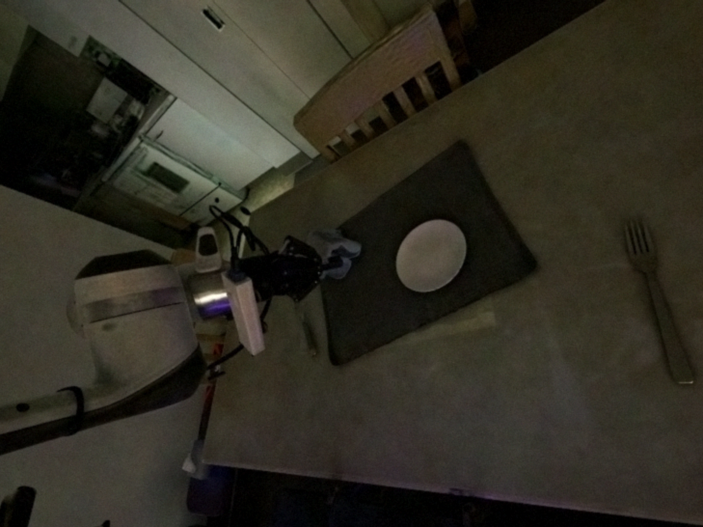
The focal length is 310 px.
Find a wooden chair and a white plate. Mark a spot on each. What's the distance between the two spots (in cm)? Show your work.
Wooden chair: pixel (398, 47), depth ≈ 70.6 cm
White plate: pixel (435, 255), depth ≈ 56.6 cm
Offset across the image ≈ 47.9 cm
Depth offset = 70.6 - 56.6 = 14.0 cm
Distance = √(offset across the image² + depth offset²) = √(47.9² + 14.0²) = 49.9 cm
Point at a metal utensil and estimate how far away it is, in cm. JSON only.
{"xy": [648, 264], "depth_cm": 38.7}
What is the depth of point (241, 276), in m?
0.383
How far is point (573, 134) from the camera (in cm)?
50.3
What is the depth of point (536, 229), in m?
0.487
